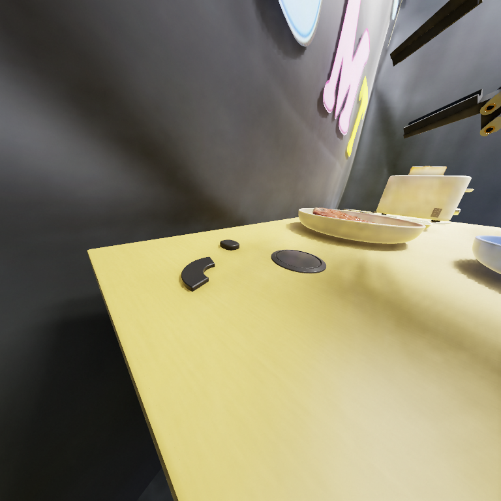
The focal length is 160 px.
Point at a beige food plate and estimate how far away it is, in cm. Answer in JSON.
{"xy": [367, 230], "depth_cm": 22.6}
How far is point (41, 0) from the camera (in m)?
0.107
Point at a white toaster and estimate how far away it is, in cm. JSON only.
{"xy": [447, 196], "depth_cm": 57.0}
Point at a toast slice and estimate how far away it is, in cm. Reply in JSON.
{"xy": [417, 169], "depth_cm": 62.4}
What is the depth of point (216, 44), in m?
0.201
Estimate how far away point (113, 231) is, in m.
0.191
